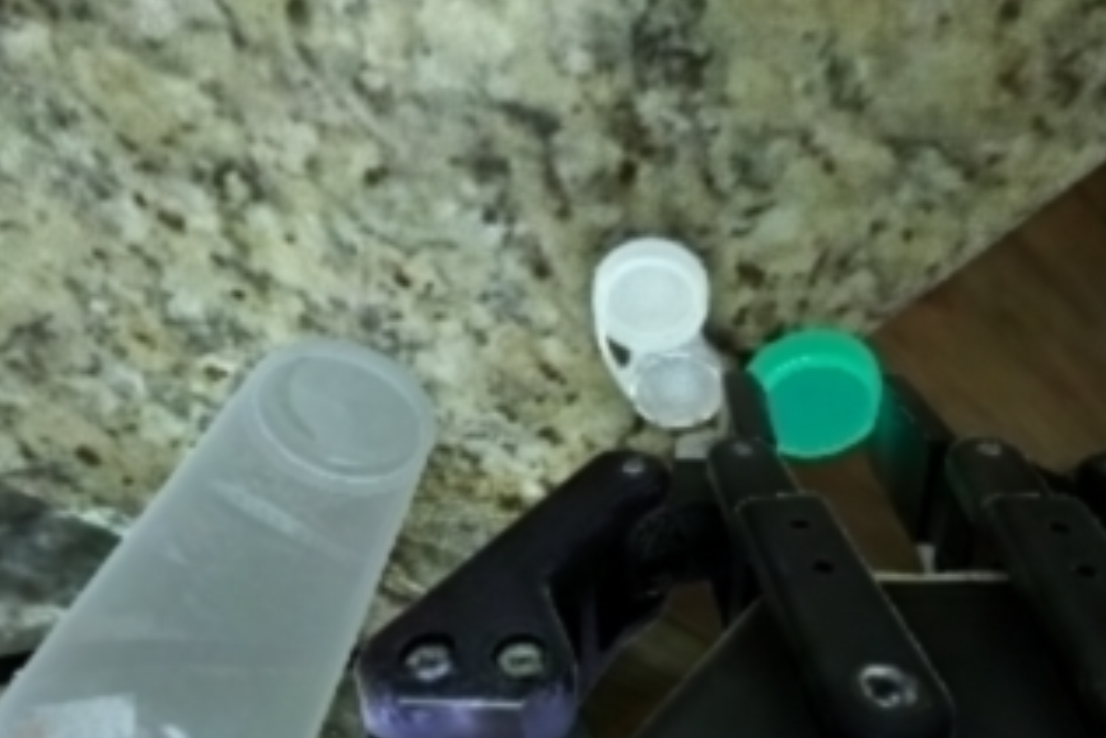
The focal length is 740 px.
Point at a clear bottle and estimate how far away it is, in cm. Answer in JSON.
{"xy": [218, 729], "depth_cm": 13.5}
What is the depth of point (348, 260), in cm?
20.6
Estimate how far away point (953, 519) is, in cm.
12.5
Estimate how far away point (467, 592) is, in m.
0.089
